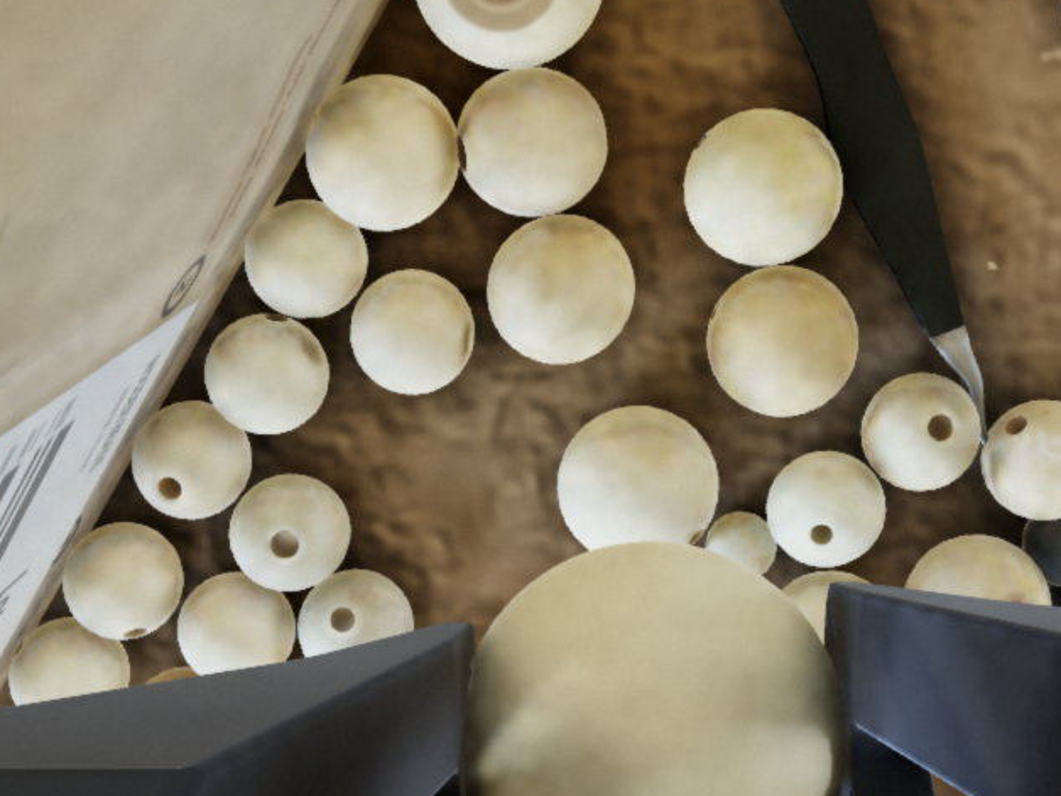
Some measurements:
| measured distance the medium bead at (110, 583) to the large bead at (533, 154) (inches) | 4 |
